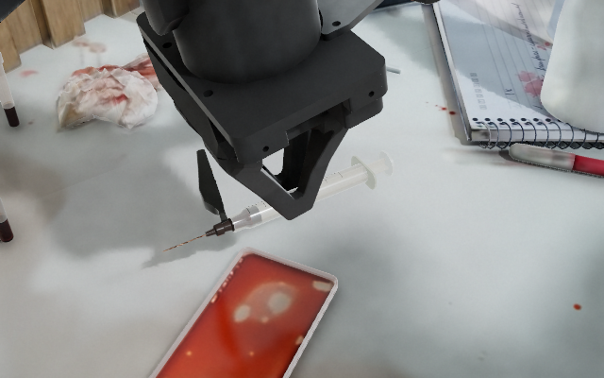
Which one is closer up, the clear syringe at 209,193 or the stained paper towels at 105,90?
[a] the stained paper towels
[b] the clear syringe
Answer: [b] the clear syringe
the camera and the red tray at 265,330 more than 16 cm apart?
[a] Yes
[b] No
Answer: [a] Yes
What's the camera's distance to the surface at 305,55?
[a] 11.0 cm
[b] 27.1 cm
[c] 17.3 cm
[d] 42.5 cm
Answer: [b] 27.1 cm
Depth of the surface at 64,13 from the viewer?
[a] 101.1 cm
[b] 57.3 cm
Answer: [b] 57.3 cm
